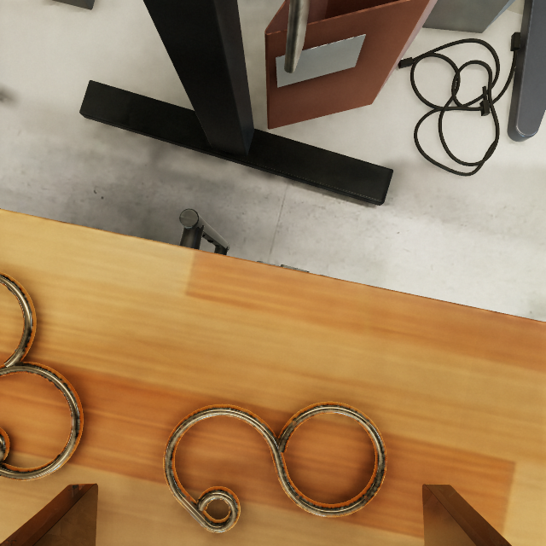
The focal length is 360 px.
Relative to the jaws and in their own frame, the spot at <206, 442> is 1.8 cm to the left, 1.2 cm up and 0.8 cm forward.
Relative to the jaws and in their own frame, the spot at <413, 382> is 5.0 cm to the right, 3.2 cm up and 0.7 cm forward.
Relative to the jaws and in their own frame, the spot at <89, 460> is 5.7 cm to the left, 0.6 cm up and 0.9 cm forward.
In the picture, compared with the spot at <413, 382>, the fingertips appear lower.
